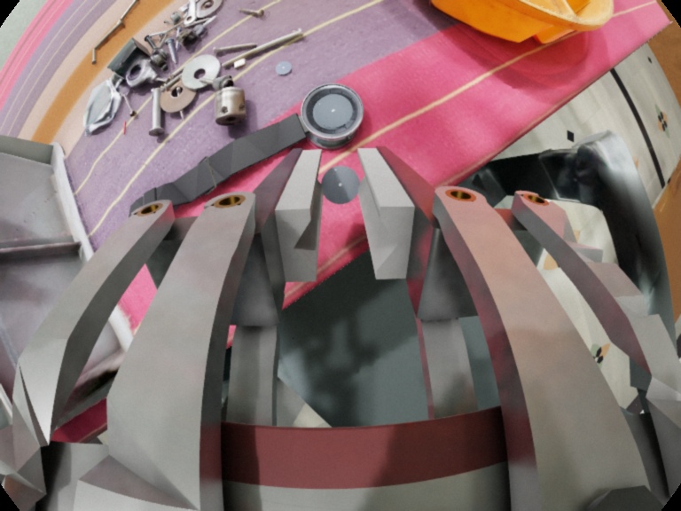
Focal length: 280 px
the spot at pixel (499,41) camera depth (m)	0.140
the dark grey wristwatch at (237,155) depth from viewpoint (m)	0.149
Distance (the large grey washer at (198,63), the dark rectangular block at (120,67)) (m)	0.066
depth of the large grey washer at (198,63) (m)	0.146
